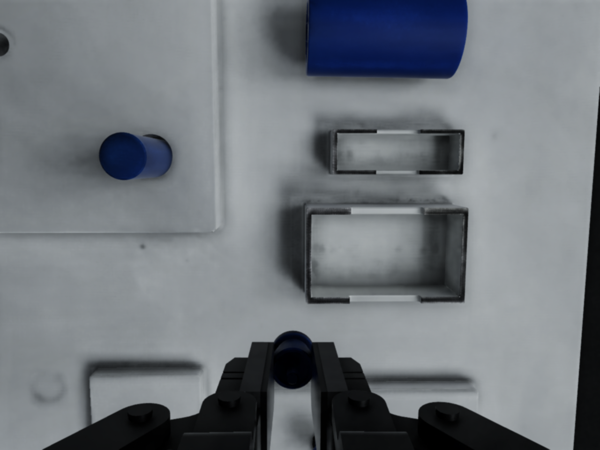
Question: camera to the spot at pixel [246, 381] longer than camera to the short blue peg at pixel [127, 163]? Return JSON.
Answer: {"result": false}

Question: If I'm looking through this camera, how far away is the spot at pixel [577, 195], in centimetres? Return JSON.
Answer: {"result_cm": 21.7}

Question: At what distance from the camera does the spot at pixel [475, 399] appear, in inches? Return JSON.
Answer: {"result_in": 8.6}

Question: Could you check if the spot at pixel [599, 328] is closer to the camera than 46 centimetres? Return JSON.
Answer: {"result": true}

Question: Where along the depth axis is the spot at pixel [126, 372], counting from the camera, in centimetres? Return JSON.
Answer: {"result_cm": 21.7}

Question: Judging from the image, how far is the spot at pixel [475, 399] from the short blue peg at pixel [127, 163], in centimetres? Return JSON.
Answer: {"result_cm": 17.8}

